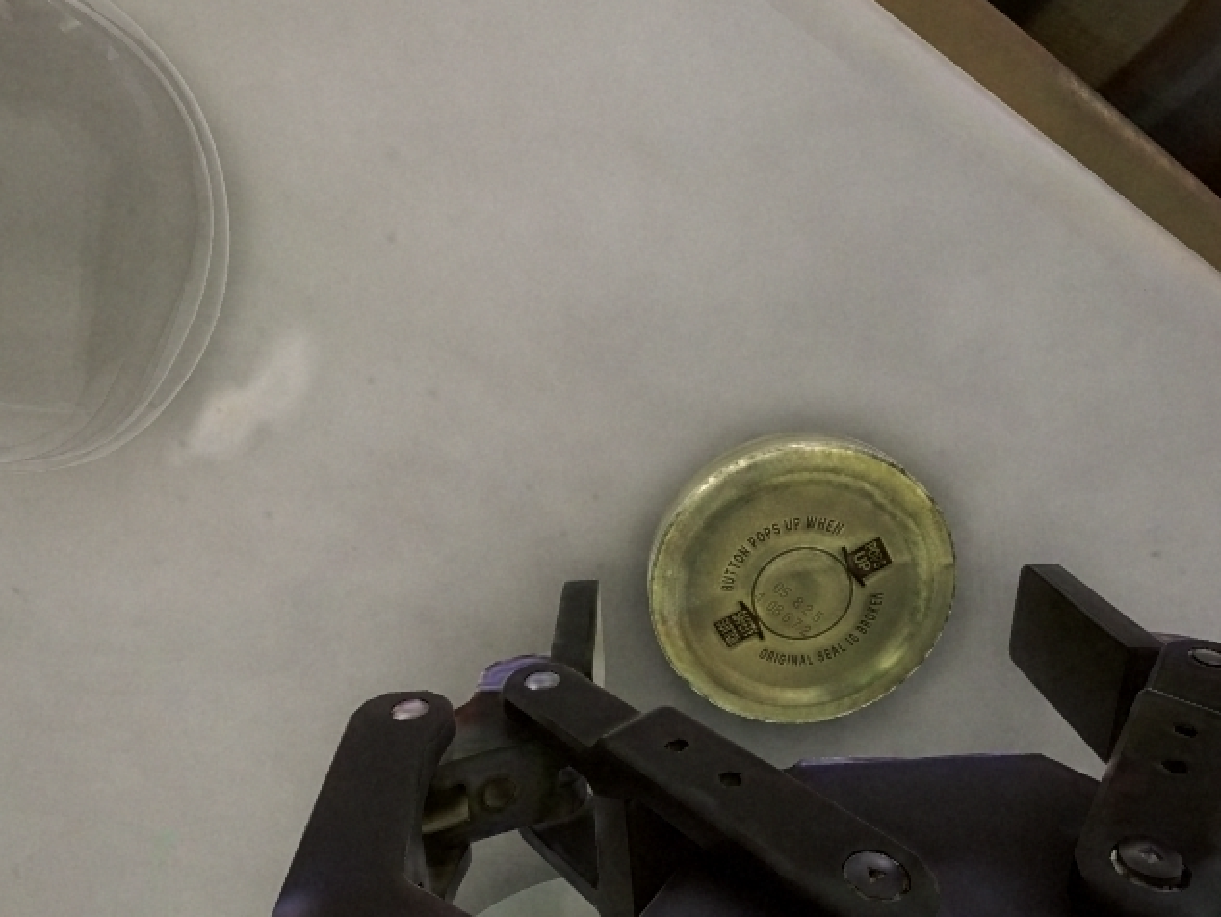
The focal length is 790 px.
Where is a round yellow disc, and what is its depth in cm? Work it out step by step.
Pixel: (834, 523)
Opposite edges: (647, 576), (957, 576)
Span in pixels = 957 - 647 = 310 px
Physical span ≈ 6.5 cm
Depth = focal length × physical span / span in pixels = 790 × 6.5 / 310 = 16.6 cm
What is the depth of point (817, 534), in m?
0.16
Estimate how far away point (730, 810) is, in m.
0.08
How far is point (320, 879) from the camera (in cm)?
8.1
